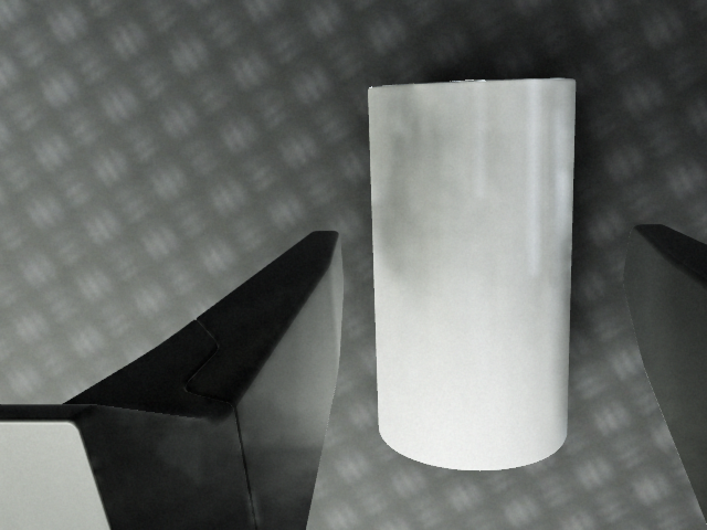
Based on this photo, what's the distance between the surface at (x=409, y=513) and the thick light grey cylinder at (x=474, y=296)? A rough figure will do. Tell me briefly.
About 0.06 m apart.

Could you estimate how far the surface at (x=172, y=347) is from the camera? A rough figure will do. Tell me briefly.
Approximately 0.07 m.

between the surface at (x=409, y=513) and the thick light grey cylinder at (x=474, y=296) which is further from camera
Tell me briefly.
The surface at (x=409, y=513), by depth.

Say which is more distant from the camera: the surface at (x=394, y=373) or the surface at (x=361, y=410). Tell me briefly.
Farther: the surface at (x=361, y=410)

Tell me how far into the scene the surface at (x=537, y=329) sits, measured from the camera. A rough figure will do. Tell me briefly.
Around 0.11 m.

How distant is the surface at (x=386, y=119) from the surface at (x=361, y=410)? A rough figure will do. Tell me briefly.
Around 0.06 m.

